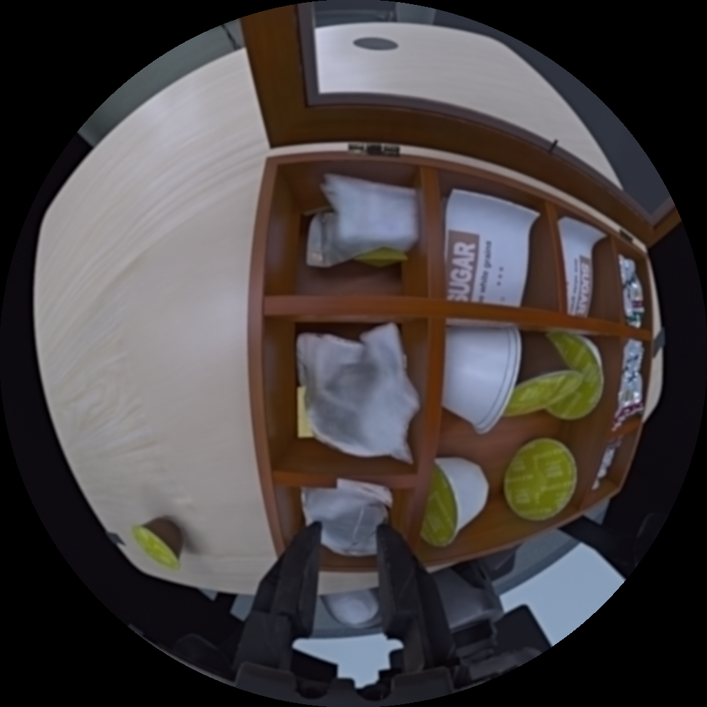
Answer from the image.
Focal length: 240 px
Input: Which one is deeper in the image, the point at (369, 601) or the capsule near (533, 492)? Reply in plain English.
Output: Of the capsule near (533, 492) and the point at (369, 601), the one sitting further away is the point at (369, 601).
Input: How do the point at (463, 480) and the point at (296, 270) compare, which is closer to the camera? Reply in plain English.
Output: The nearer to the camera, of the point at (463, 480) and the point at (296, 270), is the point at (463, 480).
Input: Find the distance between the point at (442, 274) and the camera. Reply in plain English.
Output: From the lens, the point at (442, 274) is about 7.8 cm away.
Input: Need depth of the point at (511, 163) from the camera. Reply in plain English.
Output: From the viewpoint of this photo, the point at (511, 163) is 6.8 cm away.
